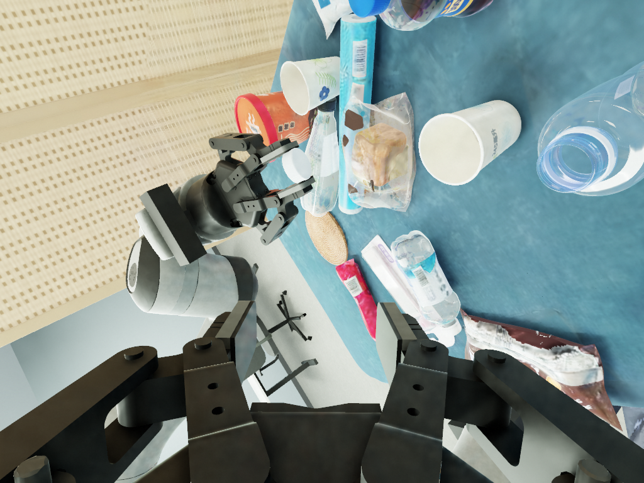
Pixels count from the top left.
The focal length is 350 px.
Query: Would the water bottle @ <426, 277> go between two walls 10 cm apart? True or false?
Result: true
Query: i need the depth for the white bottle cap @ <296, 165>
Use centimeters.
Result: 32.2
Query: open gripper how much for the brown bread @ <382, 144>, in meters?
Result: 0.100
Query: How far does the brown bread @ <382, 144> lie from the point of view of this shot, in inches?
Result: 18.2
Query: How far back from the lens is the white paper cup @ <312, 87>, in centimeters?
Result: 49.2
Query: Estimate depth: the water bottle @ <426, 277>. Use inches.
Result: 20.7
